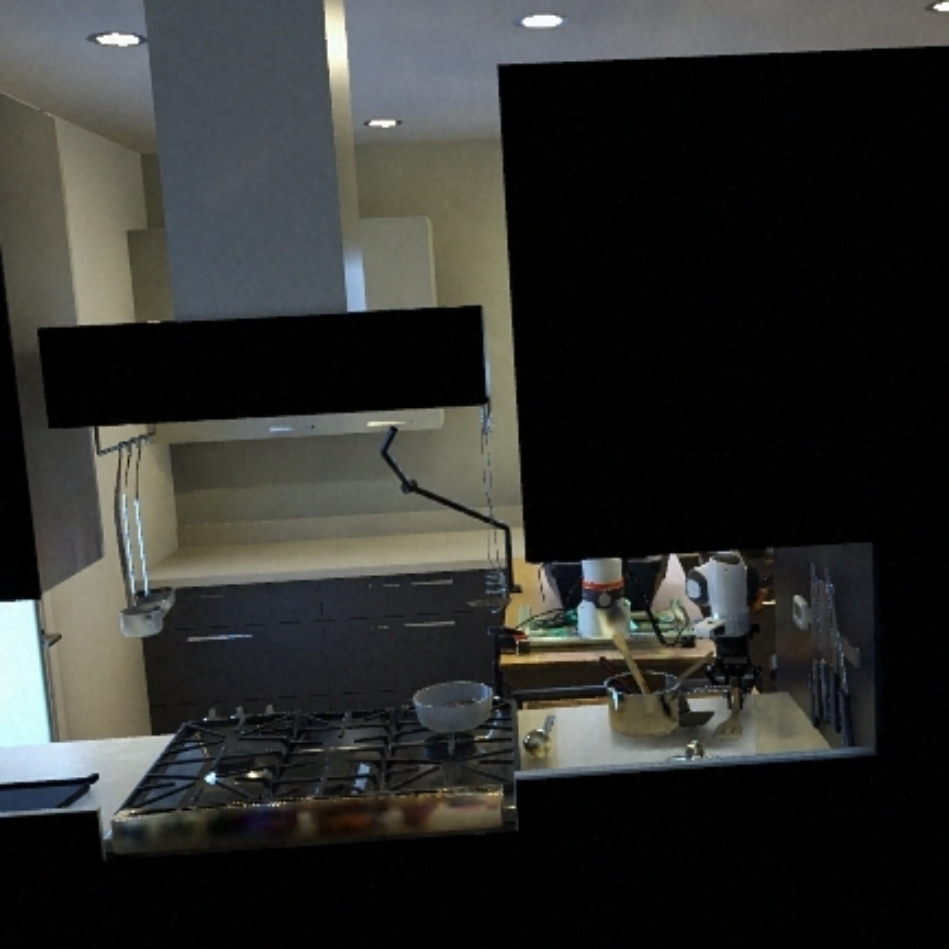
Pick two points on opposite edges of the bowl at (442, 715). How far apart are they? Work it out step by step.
True size: about 16.8 cm
Opposite edges: (415, 706), (492, 706)
Size in pixels = 492 - 415 = 77 px
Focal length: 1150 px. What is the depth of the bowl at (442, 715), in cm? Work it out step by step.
Depth = focal length * true size / size in pixels = 1150 * 16.8 / 77 = 250.9 cm
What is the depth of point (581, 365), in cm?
200.9
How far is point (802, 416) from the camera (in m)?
2.041
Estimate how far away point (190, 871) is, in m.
2.097
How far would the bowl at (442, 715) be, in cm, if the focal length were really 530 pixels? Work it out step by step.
Depth = focal length * true size / size in pixels = 530 * 16.8 / 77 = 115.6 cm
